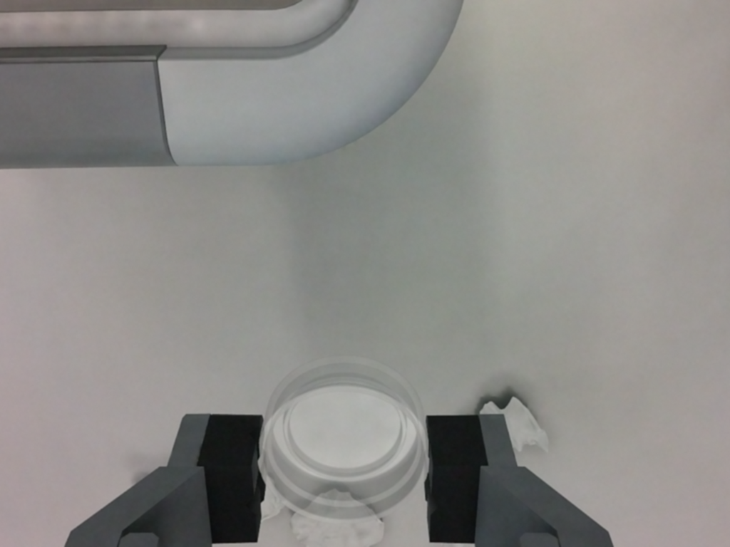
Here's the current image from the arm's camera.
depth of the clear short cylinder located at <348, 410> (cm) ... 16.5
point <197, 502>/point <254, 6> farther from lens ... point <254, 6>
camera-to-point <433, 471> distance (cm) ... 14.5
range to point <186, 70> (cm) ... 15.2
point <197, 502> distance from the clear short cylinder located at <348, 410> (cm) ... 3.5
